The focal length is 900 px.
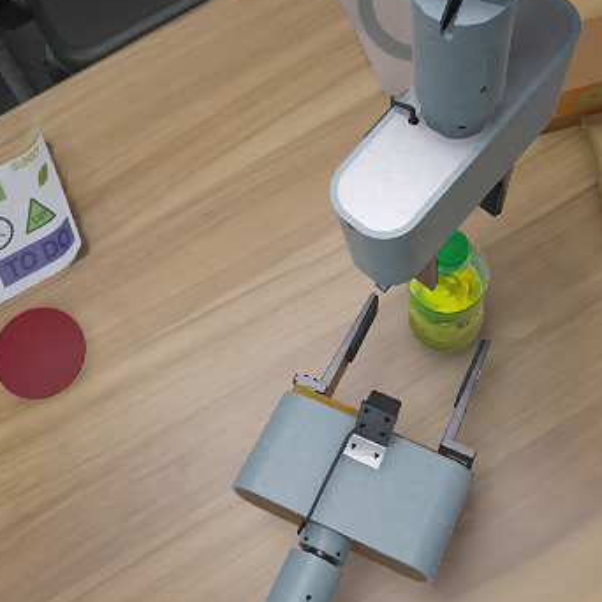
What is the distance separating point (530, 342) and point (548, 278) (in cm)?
6.2

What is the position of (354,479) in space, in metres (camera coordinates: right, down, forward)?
(0.038, 0.128, 0.639)

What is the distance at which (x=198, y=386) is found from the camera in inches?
32.58

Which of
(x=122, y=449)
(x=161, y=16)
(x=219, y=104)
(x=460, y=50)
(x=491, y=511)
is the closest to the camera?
(x=460, y=50)

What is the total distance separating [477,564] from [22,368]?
0.452 metres

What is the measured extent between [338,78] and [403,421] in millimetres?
350

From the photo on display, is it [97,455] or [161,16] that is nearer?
[97,455]

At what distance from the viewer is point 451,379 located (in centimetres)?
79.7

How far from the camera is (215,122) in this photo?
0.902 meters

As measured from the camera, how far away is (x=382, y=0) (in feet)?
2.997

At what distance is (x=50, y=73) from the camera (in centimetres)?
177.2

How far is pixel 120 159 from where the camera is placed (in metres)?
0.905

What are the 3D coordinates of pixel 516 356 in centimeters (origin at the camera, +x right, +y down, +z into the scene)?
(19.3, 5.0, 79.4)

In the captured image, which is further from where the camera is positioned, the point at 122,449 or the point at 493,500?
the point at 122,449

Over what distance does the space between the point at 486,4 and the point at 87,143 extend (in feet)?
2.120

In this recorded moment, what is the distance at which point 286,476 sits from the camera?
2.107 ft

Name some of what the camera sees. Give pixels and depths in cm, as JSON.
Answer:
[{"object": "red round coaster", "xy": [44, 351], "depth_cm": 85.4}, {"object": "white sticker sheet", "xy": [11, 252], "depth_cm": 88.9}]

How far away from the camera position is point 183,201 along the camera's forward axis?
0.882 m
